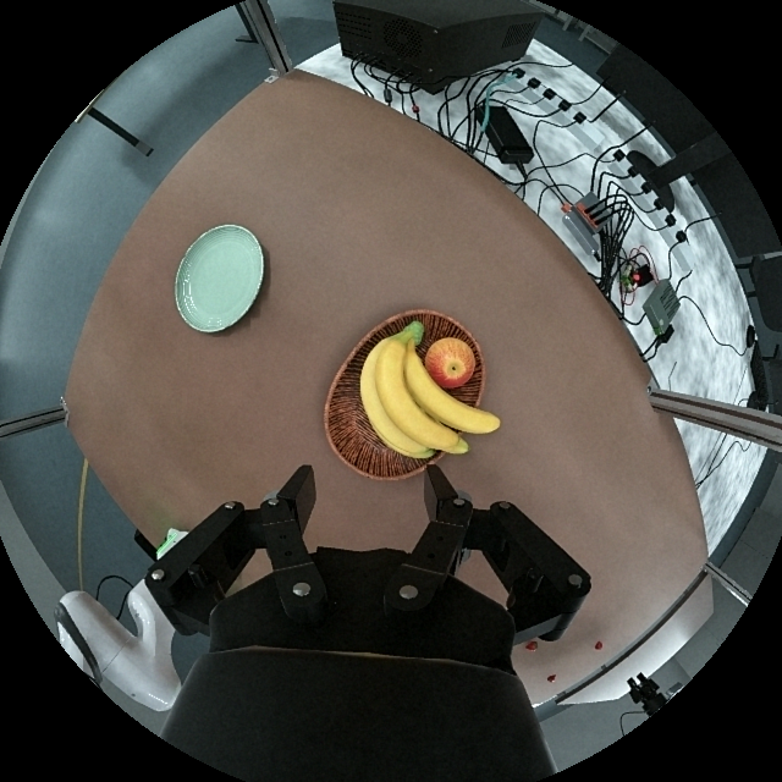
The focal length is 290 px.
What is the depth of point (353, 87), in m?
0.377
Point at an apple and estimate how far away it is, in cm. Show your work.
Location: (455, 358)
Endpoints: (425, 362), (475, 362)
Apparent size = 475 - 425 = 50 px
Actual size ≈ 7.1 cm
Depth = focal length · actual size / apparent size = 290 · 7.1 / 50 = 41.2 cm
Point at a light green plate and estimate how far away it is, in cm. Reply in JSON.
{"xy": [236, 276], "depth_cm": 43.2}
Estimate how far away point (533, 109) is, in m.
0.377
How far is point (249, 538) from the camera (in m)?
0.100
